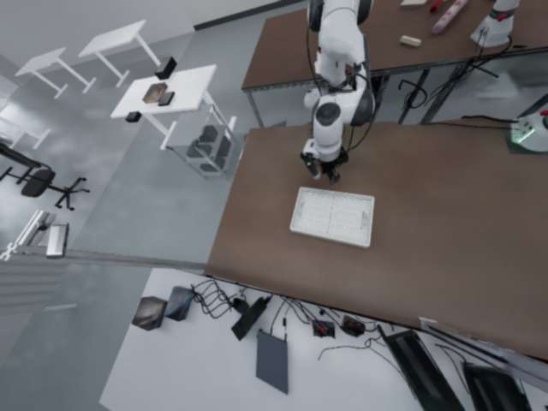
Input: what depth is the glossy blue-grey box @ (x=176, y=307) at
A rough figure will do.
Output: 0.97 m, roughly.
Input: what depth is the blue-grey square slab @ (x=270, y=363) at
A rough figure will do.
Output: 0.80 m, roughly.
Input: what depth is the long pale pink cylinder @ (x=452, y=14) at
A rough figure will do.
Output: 1.29 m, roughly.
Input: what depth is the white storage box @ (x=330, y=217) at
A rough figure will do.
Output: 0.98 m, roughly.
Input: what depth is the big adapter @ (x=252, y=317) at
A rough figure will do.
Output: 0.86 m, roughly.
